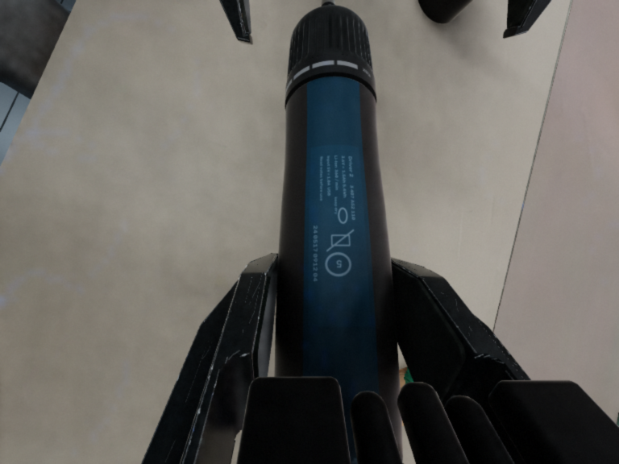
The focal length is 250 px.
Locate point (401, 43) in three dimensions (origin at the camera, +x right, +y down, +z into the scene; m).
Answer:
(0.084, -0.170, 0.227)

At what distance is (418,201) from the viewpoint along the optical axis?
232 mm

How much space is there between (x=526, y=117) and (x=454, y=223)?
0.156 meters

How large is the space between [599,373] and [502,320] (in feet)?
0.623

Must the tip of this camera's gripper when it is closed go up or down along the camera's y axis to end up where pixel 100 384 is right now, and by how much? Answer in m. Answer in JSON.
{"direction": "down", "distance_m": 0.085}

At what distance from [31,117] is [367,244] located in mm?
208

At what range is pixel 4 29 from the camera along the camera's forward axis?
8.48 inches

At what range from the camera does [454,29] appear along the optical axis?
24.6 cm

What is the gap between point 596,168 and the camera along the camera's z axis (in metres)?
0.314

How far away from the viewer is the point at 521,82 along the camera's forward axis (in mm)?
274

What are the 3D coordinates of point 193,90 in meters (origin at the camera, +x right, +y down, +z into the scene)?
(-0.081, -0.098, 0.174)

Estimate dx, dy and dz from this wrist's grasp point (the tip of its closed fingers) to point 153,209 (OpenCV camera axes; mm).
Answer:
(-112, -27, 64)

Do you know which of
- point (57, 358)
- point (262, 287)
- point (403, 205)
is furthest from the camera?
point (403, 205)

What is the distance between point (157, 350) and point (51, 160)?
0.441 feet

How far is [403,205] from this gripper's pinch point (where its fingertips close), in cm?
15.0

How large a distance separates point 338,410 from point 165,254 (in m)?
0.177

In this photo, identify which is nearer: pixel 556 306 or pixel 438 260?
pixel 438 260

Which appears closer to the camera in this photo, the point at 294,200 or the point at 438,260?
the point at 294,200

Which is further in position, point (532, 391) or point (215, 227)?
point (215, 227)

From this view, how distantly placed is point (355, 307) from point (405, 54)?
9.93 inches

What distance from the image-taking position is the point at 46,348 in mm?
150

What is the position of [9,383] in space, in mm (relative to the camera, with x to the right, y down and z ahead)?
(-174, 87, 145)

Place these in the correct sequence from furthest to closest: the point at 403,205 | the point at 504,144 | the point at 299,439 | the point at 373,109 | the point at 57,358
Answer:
the point at 504,144
the point at 403,205
the point at 57,358
the point at 373,109
the point at 299,439

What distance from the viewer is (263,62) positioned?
189mm

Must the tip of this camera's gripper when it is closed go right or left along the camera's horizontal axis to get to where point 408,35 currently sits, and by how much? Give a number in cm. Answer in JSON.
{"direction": "right", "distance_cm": 8.2}

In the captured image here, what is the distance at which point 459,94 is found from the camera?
0.811ft

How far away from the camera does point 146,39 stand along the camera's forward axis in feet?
0.544
